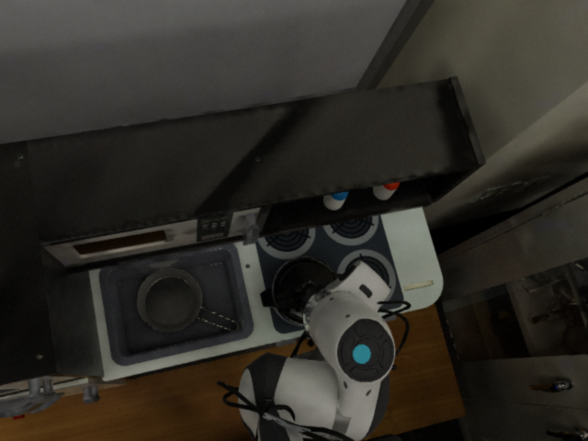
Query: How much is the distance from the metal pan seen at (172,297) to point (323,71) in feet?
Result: 1.9
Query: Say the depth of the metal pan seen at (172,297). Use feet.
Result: 3.7
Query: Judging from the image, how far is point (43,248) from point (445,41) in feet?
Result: 3.3
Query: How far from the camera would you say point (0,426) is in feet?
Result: 4.7
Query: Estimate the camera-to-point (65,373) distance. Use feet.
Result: 2.4
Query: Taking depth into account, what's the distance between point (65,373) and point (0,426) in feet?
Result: 2.9
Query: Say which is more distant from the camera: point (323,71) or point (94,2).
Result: point (323,71)
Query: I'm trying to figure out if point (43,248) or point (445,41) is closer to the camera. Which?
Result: point (43,248)
